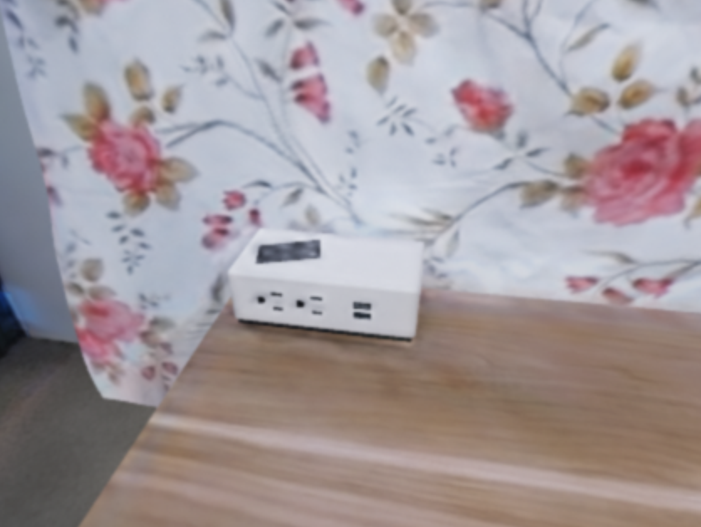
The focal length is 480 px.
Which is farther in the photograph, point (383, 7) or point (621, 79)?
point (383, 7)

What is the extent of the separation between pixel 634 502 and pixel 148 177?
39.5 centimetres

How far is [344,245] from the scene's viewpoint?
1.234 ft

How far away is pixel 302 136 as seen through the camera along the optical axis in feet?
1.285

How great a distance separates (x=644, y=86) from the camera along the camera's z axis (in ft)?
1.005

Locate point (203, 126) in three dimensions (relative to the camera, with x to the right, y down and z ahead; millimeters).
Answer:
(-116, -107, 381)

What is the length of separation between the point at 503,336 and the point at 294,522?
0.199 metres

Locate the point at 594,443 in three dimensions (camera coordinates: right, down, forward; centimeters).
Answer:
(14.3, 10.6, 27.5)

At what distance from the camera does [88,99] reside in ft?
1.166

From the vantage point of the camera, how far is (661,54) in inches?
11.75

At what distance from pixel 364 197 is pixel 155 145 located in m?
0.171

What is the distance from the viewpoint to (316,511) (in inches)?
9.66

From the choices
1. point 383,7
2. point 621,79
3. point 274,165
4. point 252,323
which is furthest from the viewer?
point 274,165

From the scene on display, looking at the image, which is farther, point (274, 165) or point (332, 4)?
point (274, 165)

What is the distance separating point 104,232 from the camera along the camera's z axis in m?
0.405

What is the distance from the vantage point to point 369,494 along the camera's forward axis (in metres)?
0.252

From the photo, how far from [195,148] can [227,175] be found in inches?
1.27
